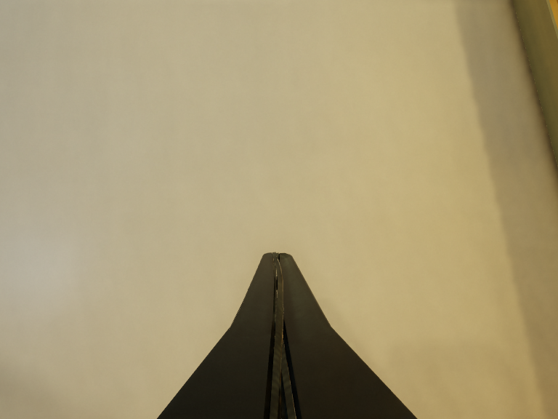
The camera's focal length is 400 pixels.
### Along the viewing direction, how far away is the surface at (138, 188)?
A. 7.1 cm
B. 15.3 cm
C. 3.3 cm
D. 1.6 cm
B.

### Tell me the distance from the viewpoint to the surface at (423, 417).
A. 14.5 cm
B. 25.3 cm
A.

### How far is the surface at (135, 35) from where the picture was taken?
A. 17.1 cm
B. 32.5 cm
A.

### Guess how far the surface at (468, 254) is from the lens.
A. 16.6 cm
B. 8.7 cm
A.

